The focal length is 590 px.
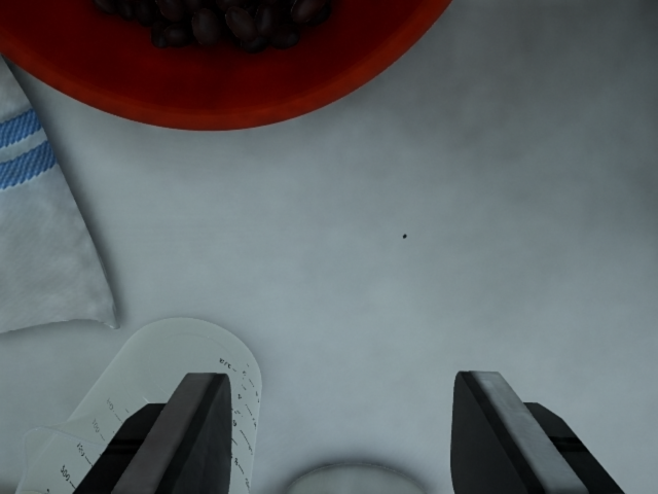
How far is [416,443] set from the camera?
0.299 metres

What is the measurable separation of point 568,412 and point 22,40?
269 millimetres

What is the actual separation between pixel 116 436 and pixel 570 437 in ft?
0.204

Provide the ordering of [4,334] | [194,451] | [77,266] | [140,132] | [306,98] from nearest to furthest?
[194,451] → [306,98] → [140,132] → [77,266] → [4,334]

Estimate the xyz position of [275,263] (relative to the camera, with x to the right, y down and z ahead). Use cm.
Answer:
(-2.3, 0.7, 25.4)

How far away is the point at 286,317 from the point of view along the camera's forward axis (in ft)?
0.877

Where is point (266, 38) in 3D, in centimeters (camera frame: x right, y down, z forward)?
(-1.9, -6.4, 18.3)

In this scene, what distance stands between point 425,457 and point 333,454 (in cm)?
4.7

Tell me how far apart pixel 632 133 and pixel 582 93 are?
26 mm

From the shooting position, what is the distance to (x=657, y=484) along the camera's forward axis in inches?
11.92

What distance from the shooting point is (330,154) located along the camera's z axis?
0.230 metres

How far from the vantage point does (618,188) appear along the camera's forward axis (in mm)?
230

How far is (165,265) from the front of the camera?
0.846 feet

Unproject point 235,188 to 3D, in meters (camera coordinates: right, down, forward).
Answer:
(-0.037, -0.023, 0.239)

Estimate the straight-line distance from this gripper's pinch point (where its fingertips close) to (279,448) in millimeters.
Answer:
218

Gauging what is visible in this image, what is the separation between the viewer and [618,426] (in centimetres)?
28.6

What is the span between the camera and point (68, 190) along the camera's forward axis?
0.780 feet

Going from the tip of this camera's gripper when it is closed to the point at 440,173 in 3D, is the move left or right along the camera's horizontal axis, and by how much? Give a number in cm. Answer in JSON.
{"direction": "right", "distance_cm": 4.1}

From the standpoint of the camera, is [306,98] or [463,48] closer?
[306,98]

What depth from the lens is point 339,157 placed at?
9.07 inches

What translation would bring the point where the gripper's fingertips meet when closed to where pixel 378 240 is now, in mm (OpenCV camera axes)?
(19, -33, 144)

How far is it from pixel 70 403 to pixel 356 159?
0.194m

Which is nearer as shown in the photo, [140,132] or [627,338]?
[140,132]

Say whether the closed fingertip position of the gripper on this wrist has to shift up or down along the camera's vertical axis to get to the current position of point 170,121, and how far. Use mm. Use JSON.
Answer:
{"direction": "up", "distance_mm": 65}

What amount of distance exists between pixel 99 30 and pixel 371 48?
0.277ft

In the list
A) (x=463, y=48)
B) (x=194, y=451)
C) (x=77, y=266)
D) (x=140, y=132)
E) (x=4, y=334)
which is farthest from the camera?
(x=4, y=334)

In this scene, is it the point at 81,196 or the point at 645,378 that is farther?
the point at 645,378
